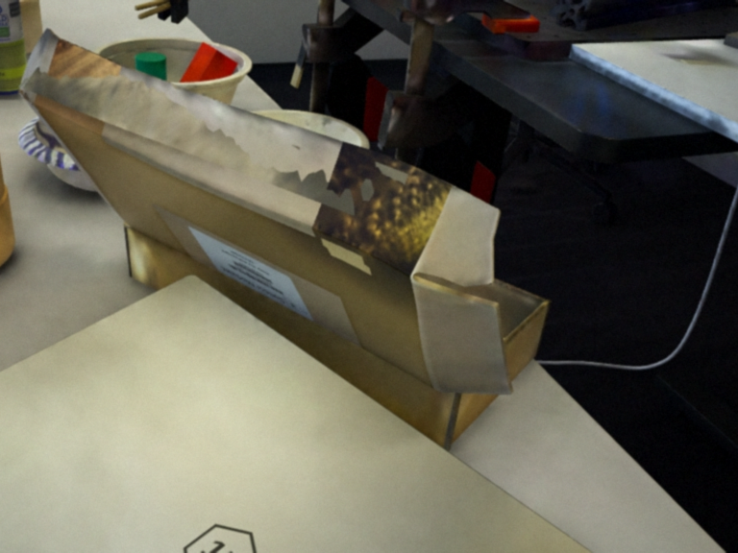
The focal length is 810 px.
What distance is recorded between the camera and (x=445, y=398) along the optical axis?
0.435 meters

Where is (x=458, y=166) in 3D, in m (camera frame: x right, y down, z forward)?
(0.075, -0.092, 0.678)

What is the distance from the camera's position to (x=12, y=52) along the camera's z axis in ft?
2.634

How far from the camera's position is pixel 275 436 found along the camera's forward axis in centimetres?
39.2

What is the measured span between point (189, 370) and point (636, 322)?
1.721 meters

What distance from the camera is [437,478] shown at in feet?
1.229

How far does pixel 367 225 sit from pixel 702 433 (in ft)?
4.959

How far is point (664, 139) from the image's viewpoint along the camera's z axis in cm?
48.8

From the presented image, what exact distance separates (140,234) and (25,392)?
0.504ft

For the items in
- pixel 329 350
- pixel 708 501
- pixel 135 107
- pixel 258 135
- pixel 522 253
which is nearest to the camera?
pixel 258 135

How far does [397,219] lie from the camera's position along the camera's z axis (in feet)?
1.098

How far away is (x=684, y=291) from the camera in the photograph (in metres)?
2.128

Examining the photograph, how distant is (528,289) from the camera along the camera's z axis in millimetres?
2054

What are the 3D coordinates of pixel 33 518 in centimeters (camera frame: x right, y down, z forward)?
(-14.6, 10.6, 35.0)

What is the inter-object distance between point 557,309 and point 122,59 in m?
1.402

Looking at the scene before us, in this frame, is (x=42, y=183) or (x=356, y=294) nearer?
(x=356, y=294)

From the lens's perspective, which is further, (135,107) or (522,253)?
(522,253)

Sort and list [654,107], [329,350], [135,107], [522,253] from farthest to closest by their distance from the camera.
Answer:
[522,253]
[654,107]
[329,350]
[135,107]

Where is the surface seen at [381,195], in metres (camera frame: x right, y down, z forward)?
(0.005, -0.034, 0.339)

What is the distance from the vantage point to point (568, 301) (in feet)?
6.640

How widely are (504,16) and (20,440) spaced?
0.451 meters

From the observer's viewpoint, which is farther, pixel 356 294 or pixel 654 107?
pixel 654 107

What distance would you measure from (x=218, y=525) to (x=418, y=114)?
1.272ft
